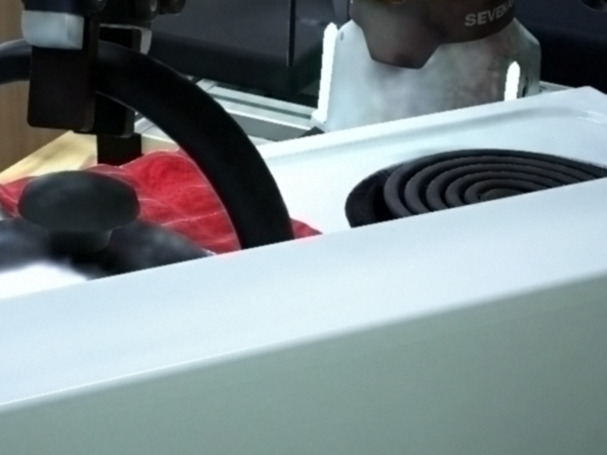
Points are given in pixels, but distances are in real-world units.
Between point (34, 83) and point (116, 179), the distance is 54 mm.
Measured from the camera, point (280, 70) sits behind point (116, 179) by 932 mm.
From the viewpoint of this photo, point (34, 83) is 652 mm away.
Of point (381, 360) and point (210, 47), the one in front from the camera's view is point (381, 360).
Point (151, 445) sits 418 mm from the camera.
In this image, the depth of point (591, 261) is roughly 473 mm.
